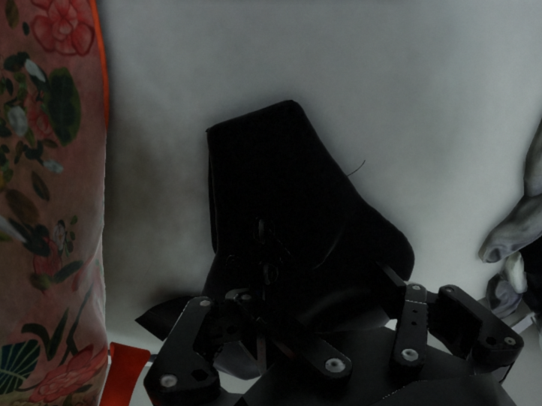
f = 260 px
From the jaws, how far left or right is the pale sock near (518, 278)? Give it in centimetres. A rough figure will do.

26 cm to the right.

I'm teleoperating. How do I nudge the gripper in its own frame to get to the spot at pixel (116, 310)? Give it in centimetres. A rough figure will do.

24 cm to the left, 11 cm down, 9 cm forward.

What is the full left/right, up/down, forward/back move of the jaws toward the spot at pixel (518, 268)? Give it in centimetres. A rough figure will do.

25 cm to the right, 3 cm down, 2 cm forward.

